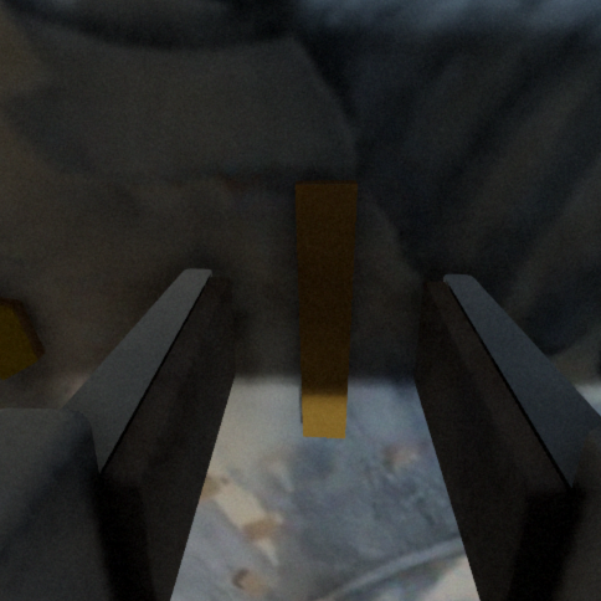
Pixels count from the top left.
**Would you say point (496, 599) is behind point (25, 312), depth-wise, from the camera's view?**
no

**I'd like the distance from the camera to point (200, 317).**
0.072 meters

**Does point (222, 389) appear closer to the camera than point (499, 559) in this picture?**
no

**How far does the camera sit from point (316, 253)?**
0.090 meters

